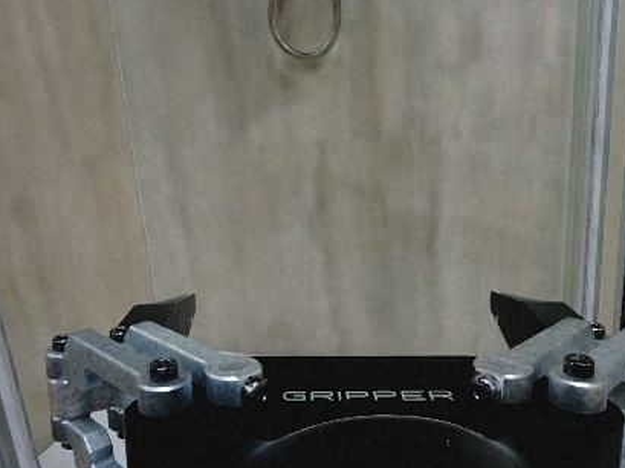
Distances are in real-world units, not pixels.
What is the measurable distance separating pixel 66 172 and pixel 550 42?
33.03 inches

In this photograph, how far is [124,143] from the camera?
1246mm

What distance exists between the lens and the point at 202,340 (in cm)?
137.9

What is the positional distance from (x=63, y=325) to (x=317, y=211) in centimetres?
50.7

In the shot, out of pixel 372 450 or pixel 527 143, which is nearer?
pixel 372 450

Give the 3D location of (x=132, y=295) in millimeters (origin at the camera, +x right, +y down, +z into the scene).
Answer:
(-380, 130, 1297)

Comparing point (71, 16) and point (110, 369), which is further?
point (71, 16)

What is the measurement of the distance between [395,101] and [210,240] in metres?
0.48

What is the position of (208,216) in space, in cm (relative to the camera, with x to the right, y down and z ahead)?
(-21.4, -3.6, 126.7)

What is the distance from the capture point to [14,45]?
0.96 meters

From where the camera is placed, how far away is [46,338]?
106.7 cm

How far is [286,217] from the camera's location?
120.9 cm

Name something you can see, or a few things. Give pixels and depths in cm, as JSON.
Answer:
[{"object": "shower door", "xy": [582, 221], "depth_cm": 57.5}]

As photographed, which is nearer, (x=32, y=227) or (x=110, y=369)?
(x=110, y=369)

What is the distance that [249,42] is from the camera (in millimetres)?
1115

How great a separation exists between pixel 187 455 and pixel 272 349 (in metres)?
1.24

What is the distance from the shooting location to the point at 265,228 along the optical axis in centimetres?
123.3

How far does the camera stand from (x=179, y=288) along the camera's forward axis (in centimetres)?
135.3
